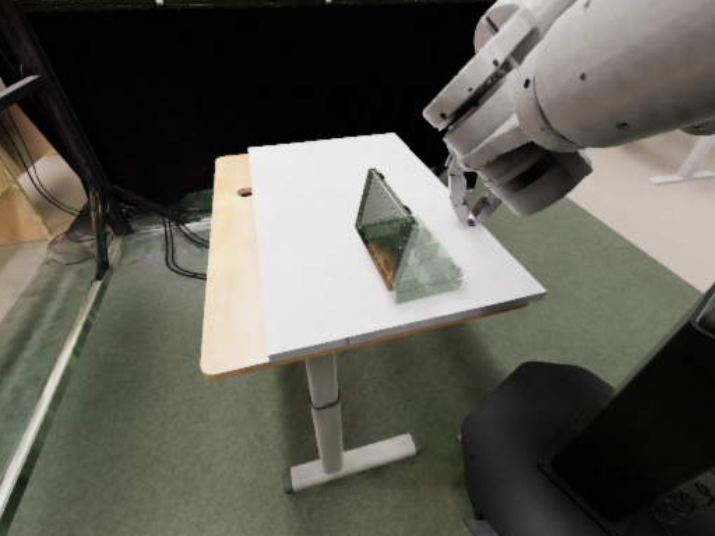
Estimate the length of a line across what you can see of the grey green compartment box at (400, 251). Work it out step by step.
Real size ≈ 22.7 cm
Endpoints: (360, 202), (436, 295)
Size in pixels = √((436 - 360)² + (295 - 202)²) = 120 px
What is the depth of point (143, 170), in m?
1.856
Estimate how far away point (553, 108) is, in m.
0.213
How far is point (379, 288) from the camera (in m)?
0.634
